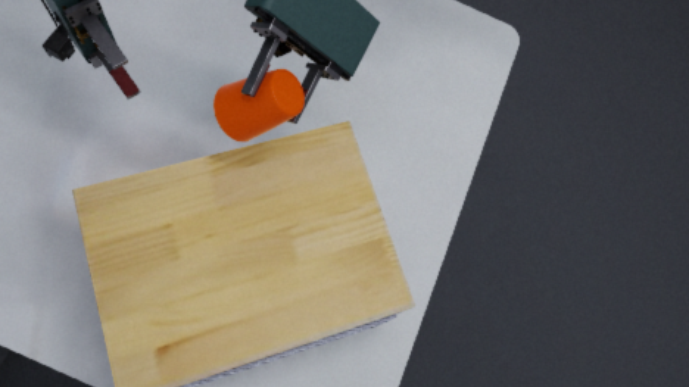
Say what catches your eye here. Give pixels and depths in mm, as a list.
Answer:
- orange cup (277, 102): 651 mm

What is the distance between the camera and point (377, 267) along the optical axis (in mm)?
782

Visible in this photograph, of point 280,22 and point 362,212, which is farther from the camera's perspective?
point 362,212

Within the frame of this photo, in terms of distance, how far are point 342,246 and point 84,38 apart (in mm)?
400

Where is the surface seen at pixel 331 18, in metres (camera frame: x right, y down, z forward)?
(-0.014, -0.194, 0.678)

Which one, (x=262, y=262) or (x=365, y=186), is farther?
(x=365, y=186)

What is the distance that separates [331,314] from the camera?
756 millimetres

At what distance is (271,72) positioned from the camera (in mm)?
660

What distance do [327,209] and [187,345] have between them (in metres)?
0.23

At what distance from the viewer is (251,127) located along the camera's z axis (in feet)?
2.24

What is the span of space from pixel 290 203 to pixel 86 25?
12.37 inches

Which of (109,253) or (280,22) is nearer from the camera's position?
(280,22)

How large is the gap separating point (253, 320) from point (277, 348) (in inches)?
1.70

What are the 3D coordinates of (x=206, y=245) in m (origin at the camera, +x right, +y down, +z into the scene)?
(-0.168, 0.063, 0.756)

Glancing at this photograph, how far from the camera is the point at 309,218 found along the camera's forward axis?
0.79 metres

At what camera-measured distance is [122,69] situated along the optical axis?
74.9cm

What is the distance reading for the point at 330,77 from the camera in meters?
0.71

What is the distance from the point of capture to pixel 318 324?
2.459ft
